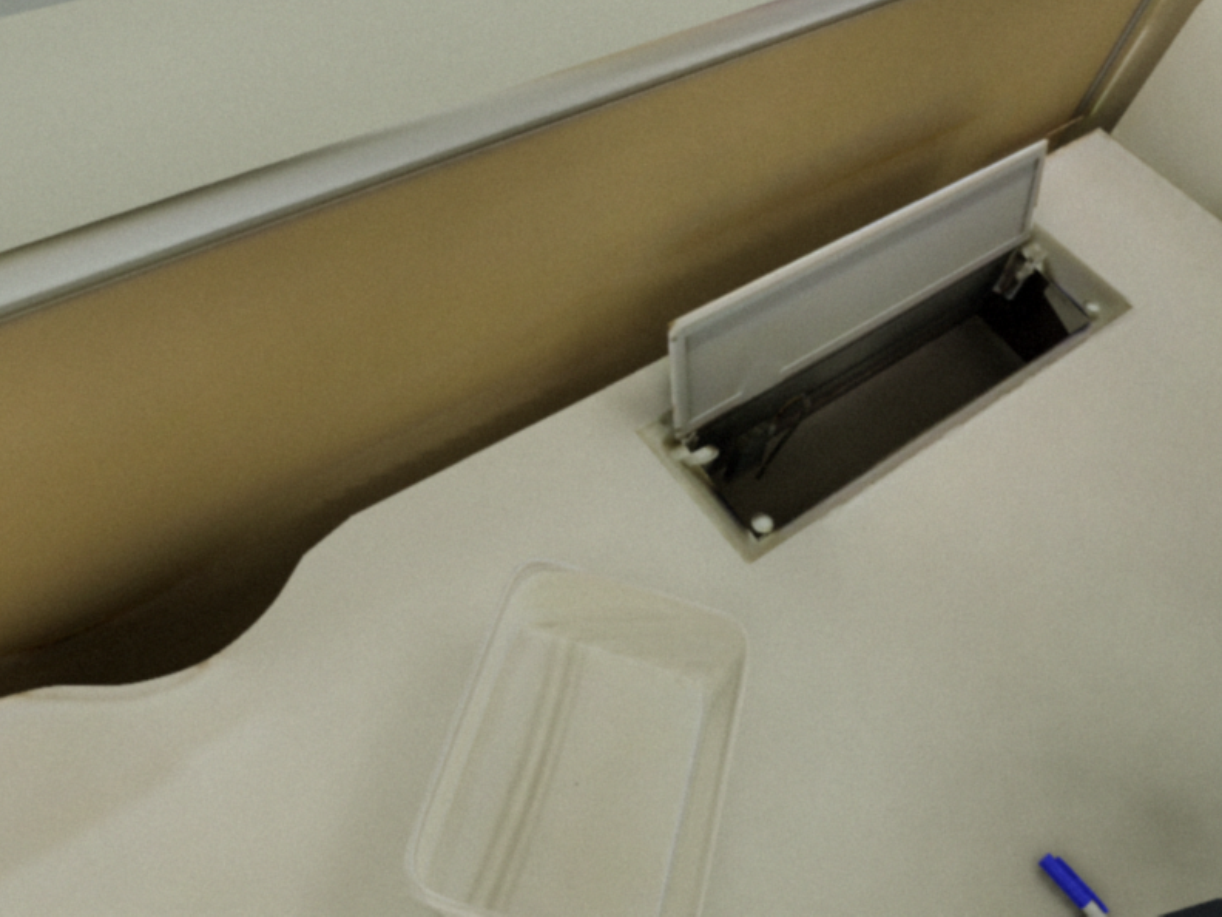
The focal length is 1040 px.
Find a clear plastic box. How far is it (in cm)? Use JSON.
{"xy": [631, 723], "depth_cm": 67.0}
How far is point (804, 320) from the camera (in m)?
0.839
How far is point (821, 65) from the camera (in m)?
0.763
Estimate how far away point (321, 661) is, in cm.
66.3
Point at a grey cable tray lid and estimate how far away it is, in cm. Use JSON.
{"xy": [1002, 210], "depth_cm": 95.4}
